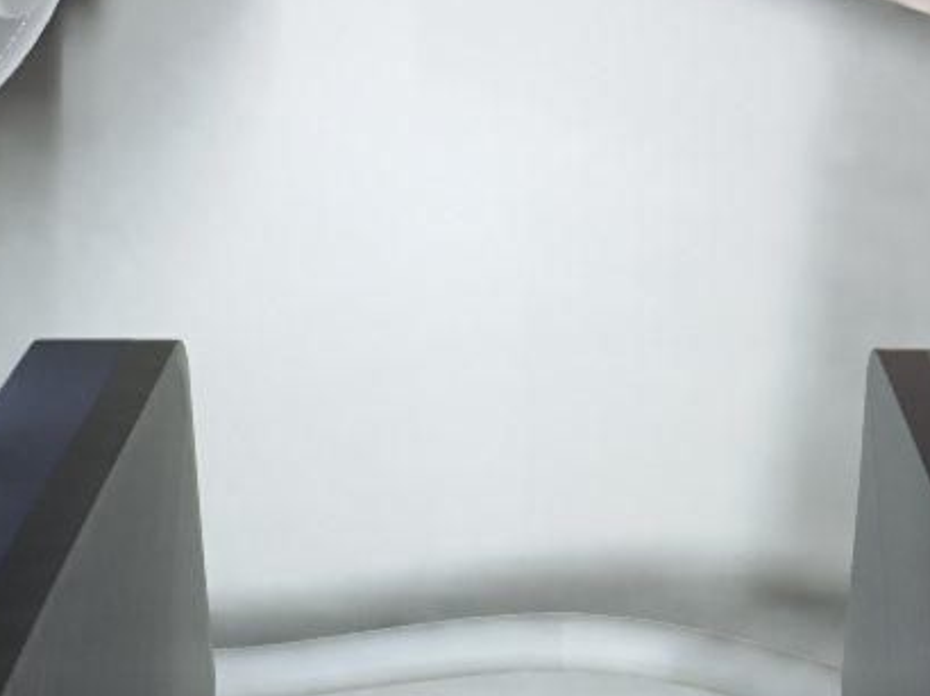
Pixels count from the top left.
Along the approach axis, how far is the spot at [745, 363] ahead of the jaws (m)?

I'd say 0.142 meters.

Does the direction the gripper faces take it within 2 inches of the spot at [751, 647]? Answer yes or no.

no

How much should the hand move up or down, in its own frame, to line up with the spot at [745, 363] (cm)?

It's 4.9 centimeters down.

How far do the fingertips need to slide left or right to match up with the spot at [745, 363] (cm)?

2.6 centimeters right, approximately.

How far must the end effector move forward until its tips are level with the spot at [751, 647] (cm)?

Close to 11.3 centimeters.

